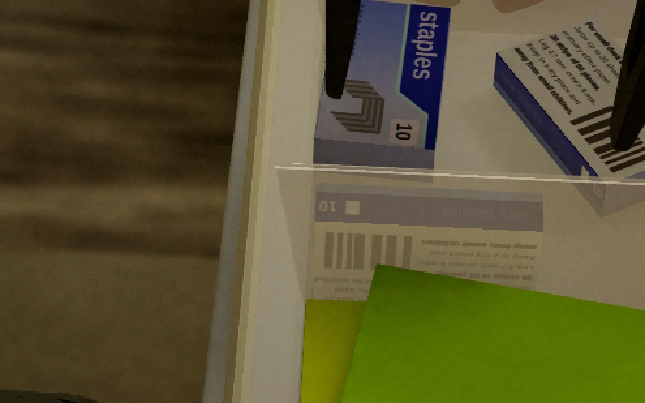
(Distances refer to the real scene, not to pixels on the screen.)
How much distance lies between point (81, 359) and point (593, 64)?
2.926 ft

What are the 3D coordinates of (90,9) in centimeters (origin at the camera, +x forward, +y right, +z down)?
(161.4, -17.1, -14.1)

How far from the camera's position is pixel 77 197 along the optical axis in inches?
58.55

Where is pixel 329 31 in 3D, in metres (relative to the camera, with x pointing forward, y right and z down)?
(0.456, 0.001, -0.035)

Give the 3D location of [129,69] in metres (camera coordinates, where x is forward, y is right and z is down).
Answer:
(1.572, -0.138, -0.094)

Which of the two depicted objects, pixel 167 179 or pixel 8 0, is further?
pixel 8 0

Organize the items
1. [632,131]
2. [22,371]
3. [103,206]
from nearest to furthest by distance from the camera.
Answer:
[632,131], [22,371], [103,206]

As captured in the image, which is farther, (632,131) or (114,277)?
(114,277)

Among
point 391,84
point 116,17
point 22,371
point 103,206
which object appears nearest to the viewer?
point 391,84

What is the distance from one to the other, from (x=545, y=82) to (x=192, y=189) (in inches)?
38.21

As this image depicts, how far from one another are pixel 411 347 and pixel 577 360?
3.6cm

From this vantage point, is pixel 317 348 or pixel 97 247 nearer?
pixel 317 348

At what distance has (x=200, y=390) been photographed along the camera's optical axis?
137.8 cm

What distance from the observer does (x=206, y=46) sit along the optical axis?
1.59 meters

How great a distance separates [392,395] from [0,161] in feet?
3.54

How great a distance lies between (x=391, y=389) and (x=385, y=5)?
127 mm

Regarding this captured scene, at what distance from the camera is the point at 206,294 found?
4.698ft

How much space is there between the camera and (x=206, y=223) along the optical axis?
1.47 metres

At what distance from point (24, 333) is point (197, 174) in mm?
177

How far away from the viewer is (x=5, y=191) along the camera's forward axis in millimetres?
1490

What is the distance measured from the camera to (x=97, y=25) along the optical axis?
1603 mm

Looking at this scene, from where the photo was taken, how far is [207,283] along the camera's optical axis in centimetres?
143.8

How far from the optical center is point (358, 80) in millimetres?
534
